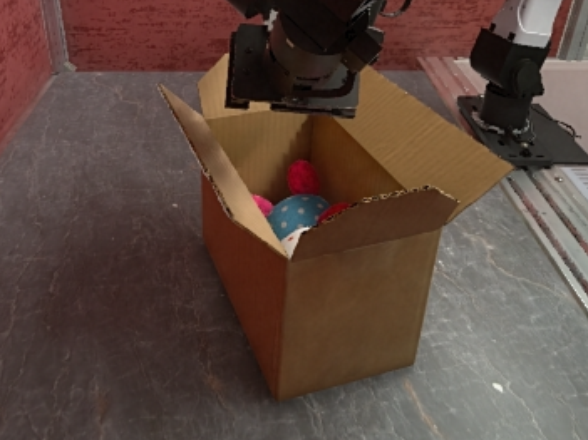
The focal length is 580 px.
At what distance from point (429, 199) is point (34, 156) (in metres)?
0.622

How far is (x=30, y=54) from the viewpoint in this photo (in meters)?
0.976

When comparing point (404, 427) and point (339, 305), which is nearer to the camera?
point (339, 305)

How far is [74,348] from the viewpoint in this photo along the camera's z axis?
0.549m

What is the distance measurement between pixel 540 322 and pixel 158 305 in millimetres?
374

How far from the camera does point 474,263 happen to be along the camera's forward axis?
0.695 metres

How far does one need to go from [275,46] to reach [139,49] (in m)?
0.820

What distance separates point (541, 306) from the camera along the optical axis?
2.134 feet

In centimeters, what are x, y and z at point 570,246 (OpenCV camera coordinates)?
(30.0, 2.3, 73.0)

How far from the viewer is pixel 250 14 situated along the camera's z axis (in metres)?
0.389

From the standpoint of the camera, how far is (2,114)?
86.5 centimetres

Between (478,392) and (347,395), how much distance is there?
112 millimetres

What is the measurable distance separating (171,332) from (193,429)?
105 millimetres

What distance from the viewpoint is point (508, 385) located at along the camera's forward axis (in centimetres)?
57.0

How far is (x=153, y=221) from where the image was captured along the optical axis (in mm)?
710

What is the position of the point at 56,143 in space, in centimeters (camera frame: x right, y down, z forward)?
(-37.3, -11.9, 84.5)

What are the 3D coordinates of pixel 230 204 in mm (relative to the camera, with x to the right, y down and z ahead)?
(-47, -12, 407)

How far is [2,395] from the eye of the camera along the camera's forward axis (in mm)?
502

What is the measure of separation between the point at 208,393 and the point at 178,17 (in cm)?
79.7
